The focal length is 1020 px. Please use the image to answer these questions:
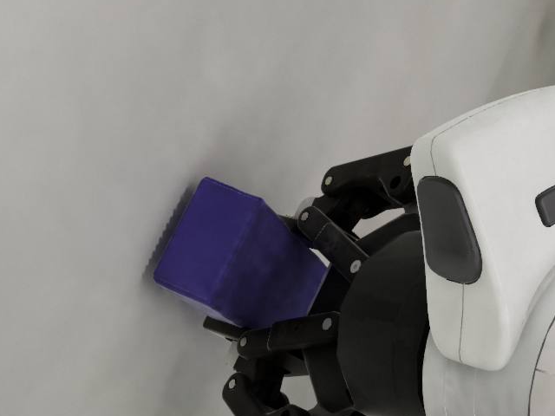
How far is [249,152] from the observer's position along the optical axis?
18.79 inches

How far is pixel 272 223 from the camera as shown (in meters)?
0.434

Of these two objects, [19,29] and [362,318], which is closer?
[19,29]

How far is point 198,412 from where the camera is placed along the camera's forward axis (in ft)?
1.738

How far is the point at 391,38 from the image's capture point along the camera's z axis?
586 millimetres

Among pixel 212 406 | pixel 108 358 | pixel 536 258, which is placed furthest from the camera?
pixel 212 406

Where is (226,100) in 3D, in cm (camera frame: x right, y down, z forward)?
(-2.2, -4.6, 44.1)

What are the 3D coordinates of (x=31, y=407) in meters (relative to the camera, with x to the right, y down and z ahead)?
(-0.093, 0.076, 0.390)

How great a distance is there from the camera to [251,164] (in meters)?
0.484

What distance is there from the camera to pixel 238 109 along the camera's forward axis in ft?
1.488

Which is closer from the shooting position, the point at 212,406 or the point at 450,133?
the point at 450,133

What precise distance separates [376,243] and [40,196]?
131mm

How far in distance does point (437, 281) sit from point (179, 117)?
0.500 feet

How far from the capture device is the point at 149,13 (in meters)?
0.369

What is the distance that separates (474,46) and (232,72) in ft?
1.136

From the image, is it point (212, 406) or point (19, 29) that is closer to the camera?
point (19, 29)

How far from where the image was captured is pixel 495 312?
0.280 meters

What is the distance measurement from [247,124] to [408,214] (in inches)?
4.01

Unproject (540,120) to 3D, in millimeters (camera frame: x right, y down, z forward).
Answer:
(77, -25, 296)

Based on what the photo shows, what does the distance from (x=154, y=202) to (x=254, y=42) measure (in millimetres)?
84

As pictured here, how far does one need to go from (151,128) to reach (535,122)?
16.0 centimetres

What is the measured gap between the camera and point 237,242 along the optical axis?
41.2 centimetres

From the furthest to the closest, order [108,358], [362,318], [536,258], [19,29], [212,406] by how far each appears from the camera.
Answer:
1. [212,406]
2. [108,358]
3. [362,318]
4. [19,29]
5. [536,258]
